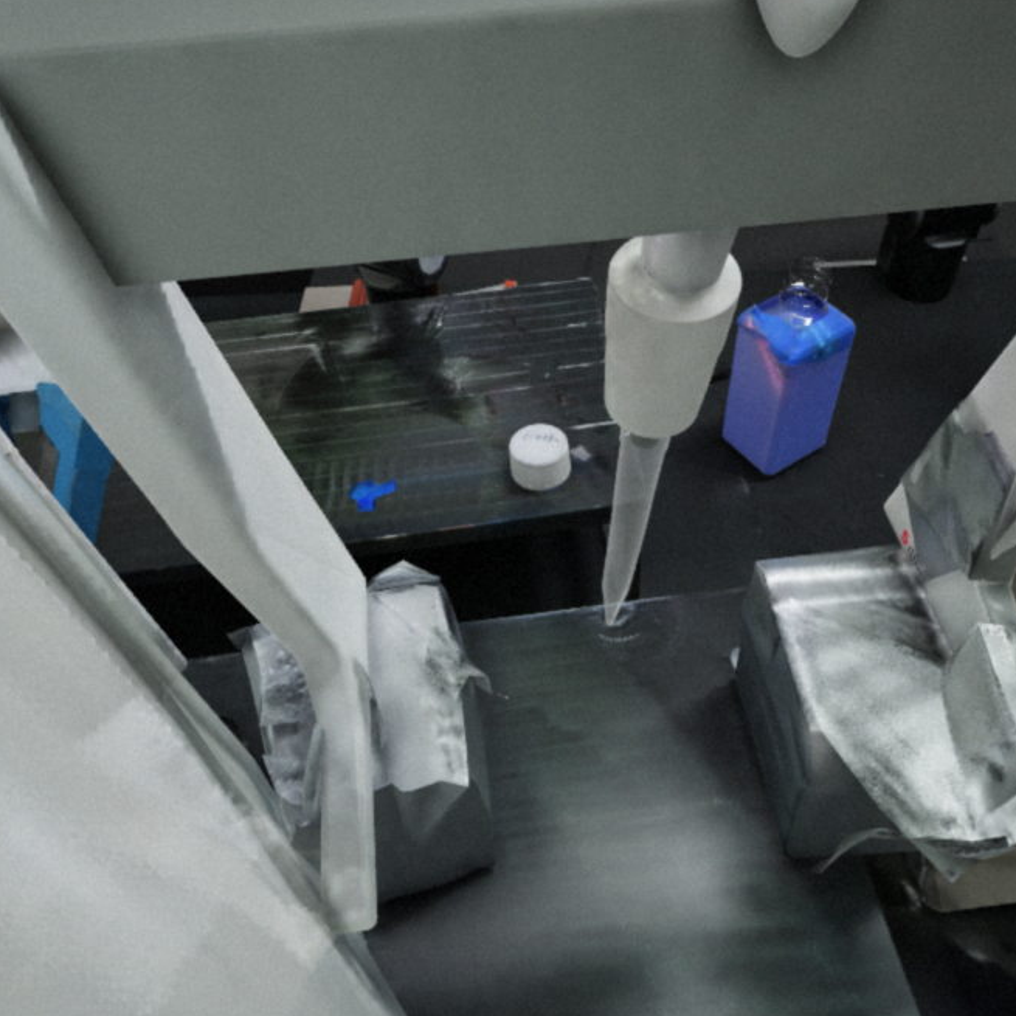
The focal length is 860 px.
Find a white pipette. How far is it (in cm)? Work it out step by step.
Pixel: (652, 301)
Opposite edges: (604, 333), (727, 333)
Size in the image = 727 - 604 = 123 px
Physical size ≈ 3.5 cm
Distance from the camera = focal length * physical size / size in the image = 860 * 3.5 / 123 = 24.5 cm
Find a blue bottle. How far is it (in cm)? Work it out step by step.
Pixel: (804, 377)
Opposite edges: (757, 468), (815, 257)
Size in the image = sqrt((815 - 757)^2 + (468 - 257)^2) = 219 px
Physical size ≈ 18.5 cm
Distance from the camera = focal length * physical size / size in the image = 860 * 18.5 / 219 = 72.6 cm
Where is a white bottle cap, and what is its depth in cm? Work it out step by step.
Pixel: (542, 445)
Opposite edges: (537, 423), (542, 489)
Size in the image = sqrt((542 - 537)^2 + (489 - 423)^2) = 66 px
Physical size ≈ 4.5 cm
Distance from the camera = focal length * physical size / size in the image = 860 * 4.5 / 66 = 58.6 cm
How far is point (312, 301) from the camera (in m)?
0.95
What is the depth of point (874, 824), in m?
0.39
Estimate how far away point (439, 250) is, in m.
0.17
